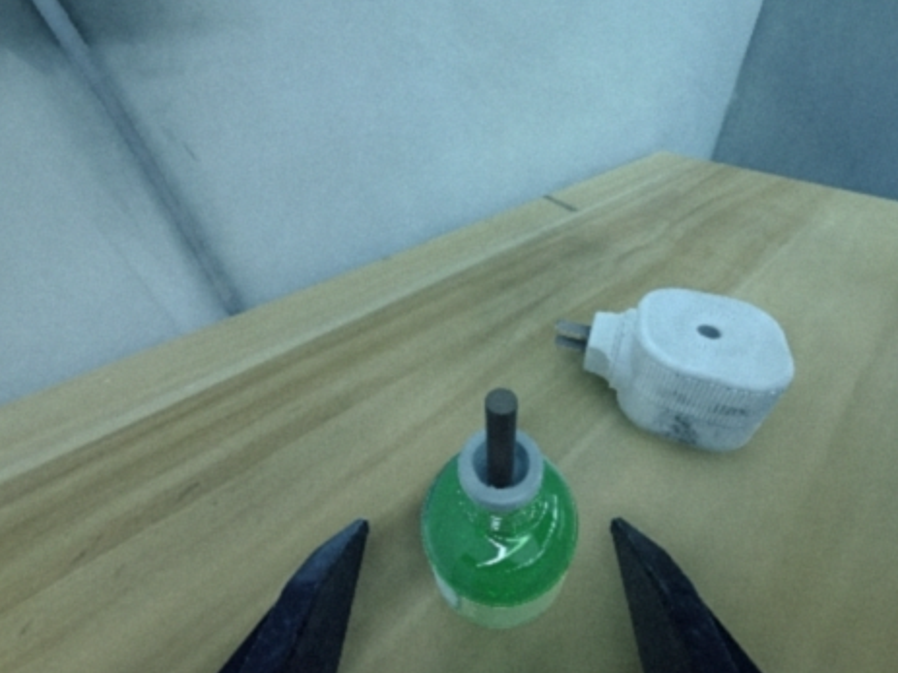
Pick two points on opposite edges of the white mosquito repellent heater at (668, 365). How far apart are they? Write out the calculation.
Actual size ≈ 6.4 cm
Opposite edges: (647, 430), (694, 290)
Size in pixels = sqrt((694 - 647)^2 + (430 - 290)^2) = 148 px
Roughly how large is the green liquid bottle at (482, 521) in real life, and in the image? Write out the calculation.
Actual size ≈ 4.3 cm
Opposite edges: (427, 555), (562, 475)
Size in pixels = sqrt((562 - 427)^2 + (555 - 475)^2) = 157 px
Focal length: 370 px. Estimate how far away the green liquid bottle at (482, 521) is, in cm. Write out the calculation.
Distance from the camera = focal length * actual size / size in pixels = 370 * 4.3 / 157 = 10.1 cm
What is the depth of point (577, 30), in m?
0.320
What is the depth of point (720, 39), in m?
0.488
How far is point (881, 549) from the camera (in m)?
0.123
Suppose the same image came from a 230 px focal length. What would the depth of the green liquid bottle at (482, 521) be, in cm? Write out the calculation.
Distance from the camera = focal length * actual size / size in pixels = 230 * 4.3 / 157 = 6.3 cm
